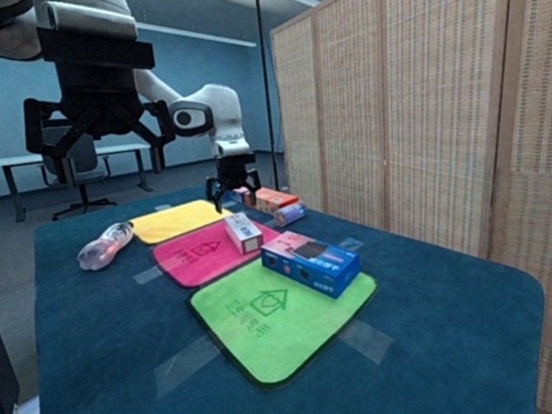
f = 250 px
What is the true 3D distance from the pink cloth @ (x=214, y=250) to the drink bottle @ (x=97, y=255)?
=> 26.8 centimeters
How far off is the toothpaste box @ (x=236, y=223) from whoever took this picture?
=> 79.6 centimeters
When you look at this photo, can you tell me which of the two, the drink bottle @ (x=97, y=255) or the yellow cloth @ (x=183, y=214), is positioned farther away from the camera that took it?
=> the yellow cloth
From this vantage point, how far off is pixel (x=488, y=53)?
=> 60.7 centimeters
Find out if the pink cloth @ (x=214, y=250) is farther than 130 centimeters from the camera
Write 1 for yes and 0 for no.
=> 0
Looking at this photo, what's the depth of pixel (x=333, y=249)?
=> 58.3 centimeters
